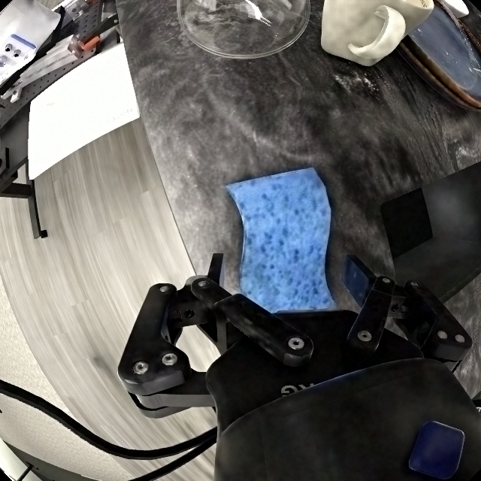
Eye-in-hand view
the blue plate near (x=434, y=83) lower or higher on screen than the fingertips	higher
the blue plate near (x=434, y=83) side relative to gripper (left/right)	right
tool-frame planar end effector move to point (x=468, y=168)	33.8 centimeters to the right; 10.2 centimeters up
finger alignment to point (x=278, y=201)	0.5 centimeters to the left; 4.1 centimeters up
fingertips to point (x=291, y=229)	2.3 centimeters
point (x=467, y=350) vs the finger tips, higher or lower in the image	lower
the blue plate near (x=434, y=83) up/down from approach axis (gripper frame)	18.6 centimeters up
